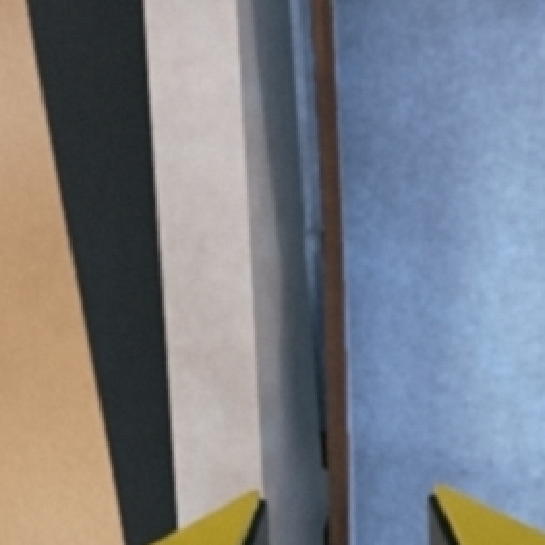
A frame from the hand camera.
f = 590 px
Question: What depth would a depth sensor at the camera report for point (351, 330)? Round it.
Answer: ~0.19 metres

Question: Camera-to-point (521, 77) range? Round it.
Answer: ~0.17 metres

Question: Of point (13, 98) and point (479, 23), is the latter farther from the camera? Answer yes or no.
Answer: no

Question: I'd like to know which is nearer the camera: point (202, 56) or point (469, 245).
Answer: point (202, 56)

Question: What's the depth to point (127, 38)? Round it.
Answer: ~0.23 metres

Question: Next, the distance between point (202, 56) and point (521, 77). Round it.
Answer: ~0.09 metres

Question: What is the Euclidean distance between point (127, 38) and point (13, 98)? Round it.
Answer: ~1.06 metres

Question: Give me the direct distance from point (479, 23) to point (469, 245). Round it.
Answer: ~0.06 metres

